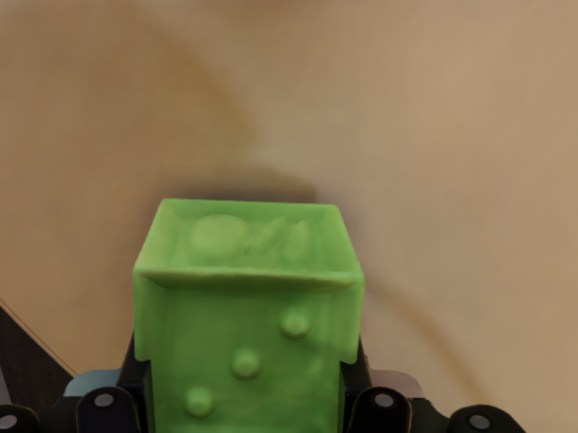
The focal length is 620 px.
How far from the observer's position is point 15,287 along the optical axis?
214 millimetres

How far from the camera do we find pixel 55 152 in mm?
199

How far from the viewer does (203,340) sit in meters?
0.150

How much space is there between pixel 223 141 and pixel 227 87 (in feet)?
0.057

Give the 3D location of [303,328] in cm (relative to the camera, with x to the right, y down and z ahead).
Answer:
(0.3, 2.7, 14.8)

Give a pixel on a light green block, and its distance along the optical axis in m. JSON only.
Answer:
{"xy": [239, 339], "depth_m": 0.151}

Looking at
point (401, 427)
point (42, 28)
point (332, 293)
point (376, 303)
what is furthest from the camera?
point (376, 303)

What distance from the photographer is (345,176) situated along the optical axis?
8.15 inches

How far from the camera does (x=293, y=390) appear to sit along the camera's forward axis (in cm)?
15.6

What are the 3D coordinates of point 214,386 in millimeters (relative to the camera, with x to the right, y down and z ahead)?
(-19, 42, 154)

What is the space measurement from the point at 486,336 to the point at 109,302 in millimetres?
136

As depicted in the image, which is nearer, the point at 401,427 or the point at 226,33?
the point at 401,427

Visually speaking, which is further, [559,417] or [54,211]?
[559,417]

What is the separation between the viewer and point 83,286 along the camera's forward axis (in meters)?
0.215

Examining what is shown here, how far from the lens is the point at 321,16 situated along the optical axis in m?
0.190

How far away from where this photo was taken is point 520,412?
24.1cm

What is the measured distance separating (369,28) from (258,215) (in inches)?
2.63

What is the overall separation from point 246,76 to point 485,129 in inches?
3.10
